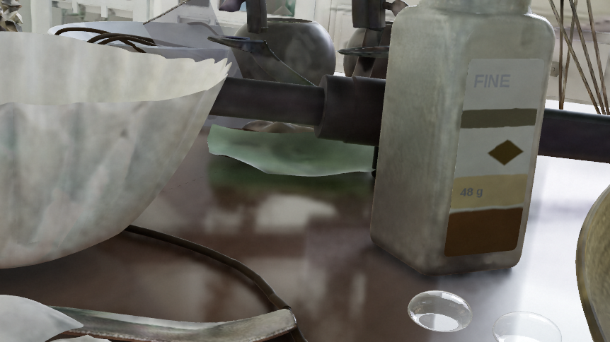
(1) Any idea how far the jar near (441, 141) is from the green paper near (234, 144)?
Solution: Looks like 18.4cm.
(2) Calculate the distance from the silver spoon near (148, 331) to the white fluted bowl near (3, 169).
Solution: Roughly 5.7cm.
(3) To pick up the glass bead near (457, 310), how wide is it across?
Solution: I'd estimate 1.9cm.
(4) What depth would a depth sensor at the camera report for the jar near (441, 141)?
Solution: Approximately 26.5cm.
